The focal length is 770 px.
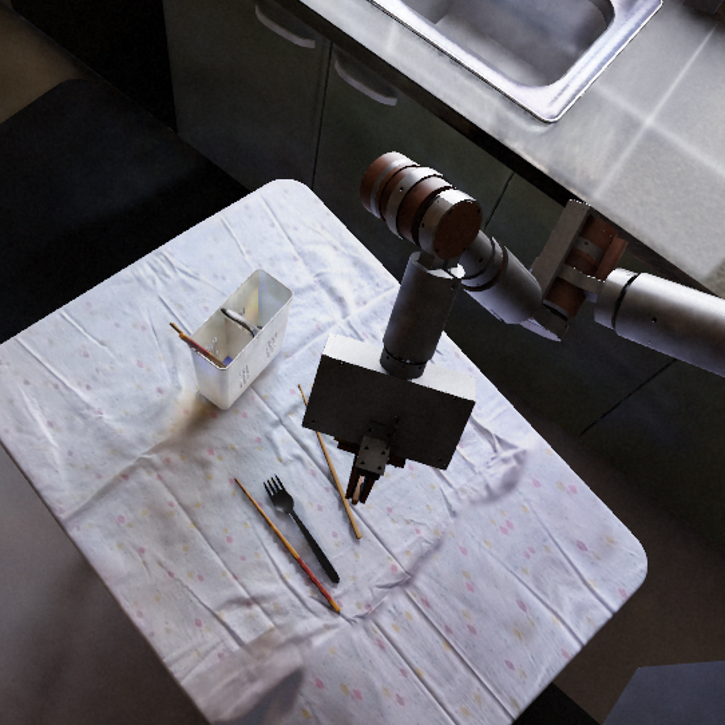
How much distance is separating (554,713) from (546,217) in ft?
2.899

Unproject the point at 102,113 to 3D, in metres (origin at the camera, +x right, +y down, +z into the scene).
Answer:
(-0.738, -0.708, 2.192)

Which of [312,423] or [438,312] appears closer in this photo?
[438,312]

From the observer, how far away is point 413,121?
1.416m

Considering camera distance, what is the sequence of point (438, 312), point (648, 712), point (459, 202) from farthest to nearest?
point (648, 712)
point (438, 312)
point (459, 202)

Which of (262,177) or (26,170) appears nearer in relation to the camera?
(262,177)

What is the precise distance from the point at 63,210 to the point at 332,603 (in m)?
1.463

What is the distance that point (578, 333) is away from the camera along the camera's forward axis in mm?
1556

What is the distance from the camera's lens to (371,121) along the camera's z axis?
149.4 cm

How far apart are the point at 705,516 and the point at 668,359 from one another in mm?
512

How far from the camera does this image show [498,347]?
1.782m

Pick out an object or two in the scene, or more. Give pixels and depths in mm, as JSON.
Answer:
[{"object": "black plastic fork", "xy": [278, 502], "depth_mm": 1078}]

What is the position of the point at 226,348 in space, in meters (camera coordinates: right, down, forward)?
(-0.200, -0.021, 1.132)

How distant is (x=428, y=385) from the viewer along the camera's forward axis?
0.683 metres

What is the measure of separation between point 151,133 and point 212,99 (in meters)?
0.457

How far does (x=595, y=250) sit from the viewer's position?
0.866m

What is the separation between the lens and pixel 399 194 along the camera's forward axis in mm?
628

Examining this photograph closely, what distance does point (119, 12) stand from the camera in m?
1.792
